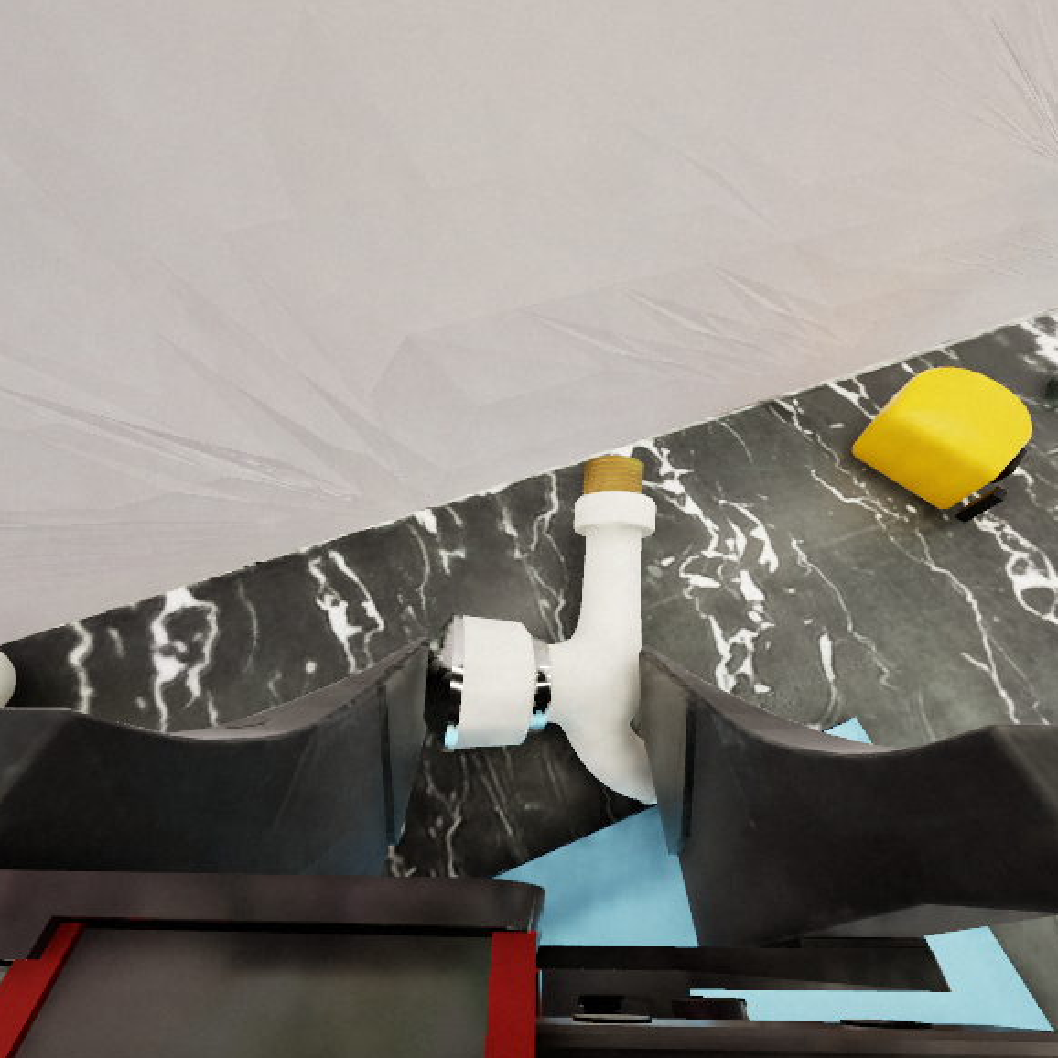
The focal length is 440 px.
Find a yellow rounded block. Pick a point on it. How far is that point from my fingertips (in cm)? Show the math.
Where the fingertips would meet: pixel (534, 638), depth ≈ 14.5 cm
Yellow rounded block: pixel (967, 453), depth ≈ 18.3 cm
Ahead = object depth - fingertip depth = 18.3 - 14.5 = 3.8 cm
Right of the fingertips ≈ 18.0 cm
Down from the fingertips ≈ -7.2 cm
Total distance = √(ahead² + right² + down²) = √(3.8² + 18.0² + (-7.2)²) = 19.8 cm
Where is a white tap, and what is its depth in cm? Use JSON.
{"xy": [537, 681], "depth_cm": 12.6}
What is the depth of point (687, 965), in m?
0.06
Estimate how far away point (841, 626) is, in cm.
18.2
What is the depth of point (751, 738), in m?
0.08
